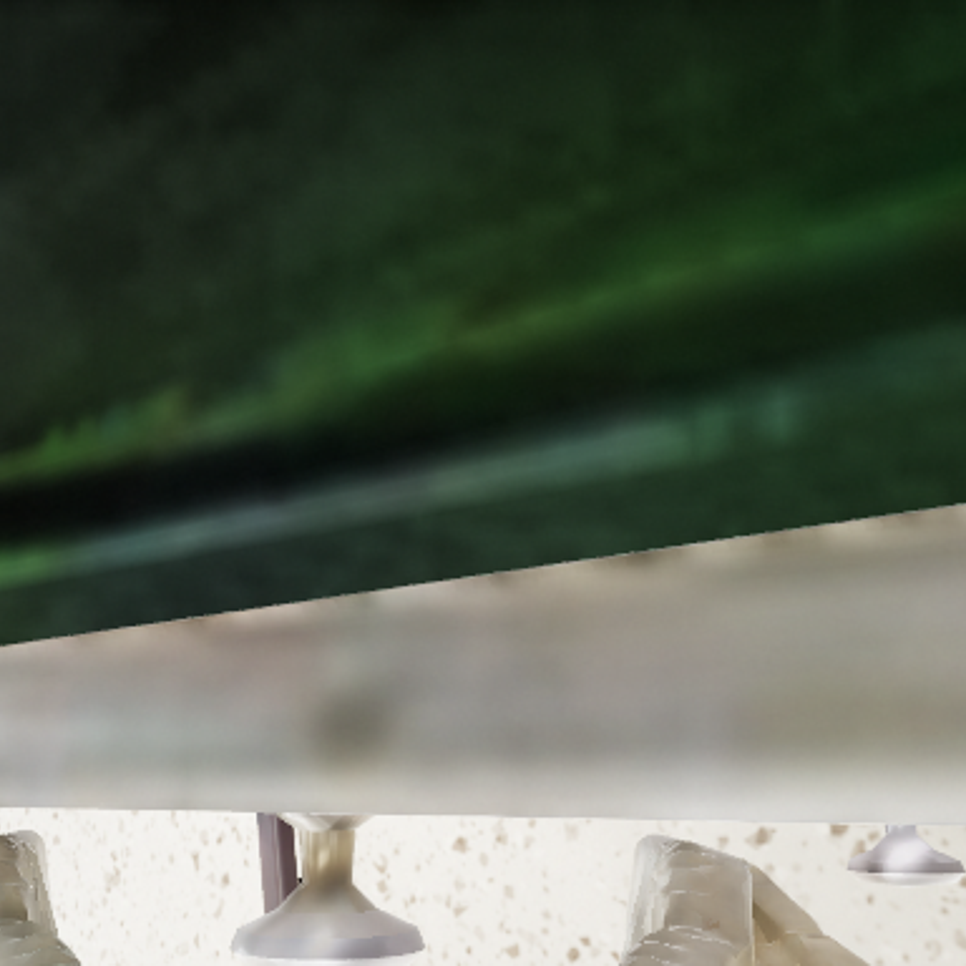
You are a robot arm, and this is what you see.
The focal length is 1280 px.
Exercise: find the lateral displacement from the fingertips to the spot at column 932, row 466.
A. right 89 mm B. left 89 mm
A. right 89 mm
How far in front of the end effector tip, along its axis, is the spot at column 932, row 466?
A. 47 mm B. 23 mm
B. 23 mm
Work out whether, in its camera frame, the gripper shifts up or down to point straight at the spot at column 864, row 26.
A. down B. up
B. up
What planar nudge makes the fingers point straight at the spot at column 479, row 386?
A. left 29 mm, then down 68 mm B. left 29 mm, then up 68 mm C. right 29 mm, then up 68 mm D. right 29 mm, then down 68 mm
C. right 29 mm, then up 68 mm
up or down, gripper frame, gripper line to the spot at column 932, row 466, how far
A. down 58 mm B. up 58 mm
B. up 58 mm
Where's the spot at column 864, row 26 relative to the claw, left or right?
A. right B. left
A. right
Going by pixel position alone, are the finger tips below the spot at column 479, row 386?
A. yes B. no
A. yes
